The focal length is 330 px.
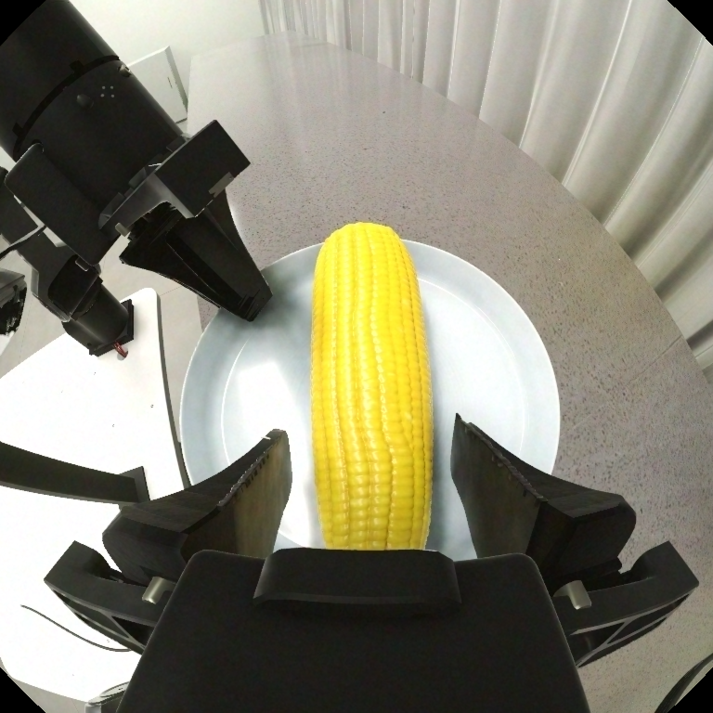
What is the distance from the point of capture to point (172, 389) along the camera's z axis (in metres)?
1.191

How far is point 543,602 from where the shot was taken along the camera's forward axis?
0.071 feet

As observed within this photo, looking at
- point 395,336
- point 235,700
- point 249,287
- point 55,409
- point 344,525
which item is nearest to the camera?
point 235,700

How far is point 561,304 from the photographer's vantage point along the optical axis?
1.037ft

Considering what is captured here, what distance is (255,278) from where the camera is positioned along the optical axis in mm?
147

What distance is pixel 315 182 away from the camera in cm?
41.4

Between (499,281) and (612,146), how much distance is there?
0.323m

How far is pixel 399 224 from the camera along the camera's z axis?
36.9 centimetres

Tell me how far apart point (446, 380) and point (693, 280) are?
1.492 ft

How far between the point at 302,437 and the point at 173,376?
51.55 inches

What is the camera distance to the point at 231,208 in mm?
400

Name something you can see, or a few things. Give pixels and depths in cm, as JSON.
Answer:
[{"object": "yellow corn", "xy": [363, 317], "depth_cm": 10.9}]

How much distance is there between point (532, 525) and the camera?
5.3 centimetres

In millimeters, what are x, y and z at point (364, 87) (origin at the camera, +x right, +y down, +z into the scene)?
(19, -642, 593)

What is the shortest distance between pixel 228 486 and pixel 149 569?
0.096 feet

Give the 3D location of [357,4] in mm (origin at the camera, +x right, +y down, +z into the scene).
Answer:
(5, -1245, 663)

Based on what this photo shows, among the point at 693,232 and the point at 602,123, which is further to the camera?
the point at 602,123

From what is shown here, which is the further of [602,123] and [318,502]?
[602,123]
